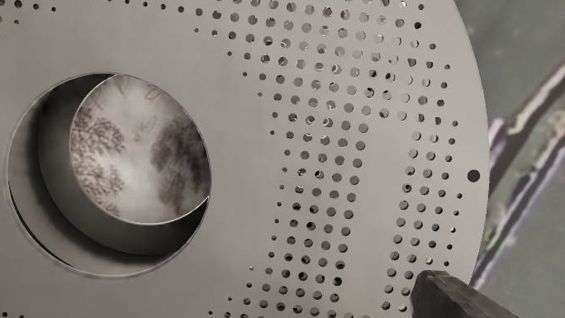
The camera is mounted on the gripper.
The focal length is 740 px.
- With respect to the TCP, which is closer, the spot at (x=492, y=60) or the spot at (x=328, y=62)?
- The answer is the spot at (x=328, y=62).
- On which side, left or right, of the fingers is the spot at (x=441, y=268)?
- Should be right.
- would 4 cm of forward travel leave the gripper short of the spot at (x=441, y=268)
- No.
